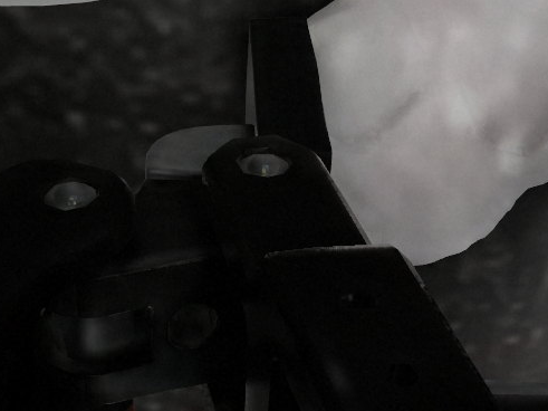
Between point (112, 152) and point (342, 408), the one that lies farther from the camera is point (112, 152).
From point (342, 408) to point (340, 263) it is 17 millimetres.
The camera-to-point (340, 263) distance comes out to 103 millimetres.
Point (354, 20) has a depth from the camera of 161 millimetres.
